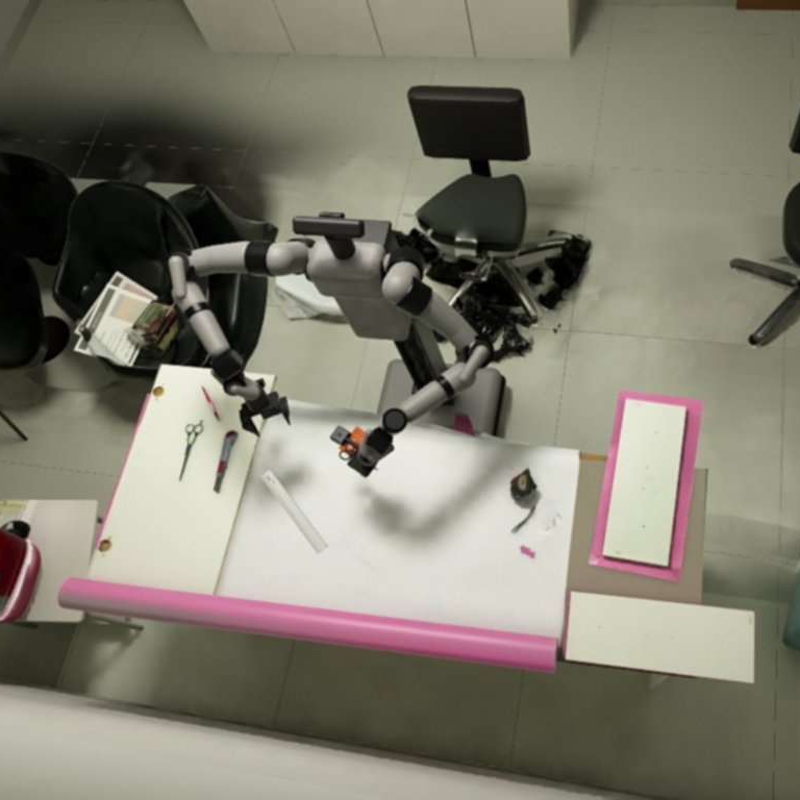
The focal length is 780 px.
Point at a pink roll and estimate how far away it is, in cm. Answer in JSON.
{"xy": [144, 606], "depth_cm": 211.8}
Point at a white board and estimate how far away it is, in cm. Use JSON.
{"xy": [603, 622], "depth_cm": 200.8}
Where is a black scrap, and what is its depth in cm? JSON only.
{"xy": [572, 264], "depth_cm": 347.2}
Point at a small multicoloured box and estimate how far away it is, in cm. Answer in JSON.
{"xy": [172, 320], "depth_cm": 310.3}
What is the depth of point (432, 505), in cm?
222.5
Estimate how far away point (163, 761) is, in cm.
118.9
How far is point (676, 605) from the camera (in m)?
2.003
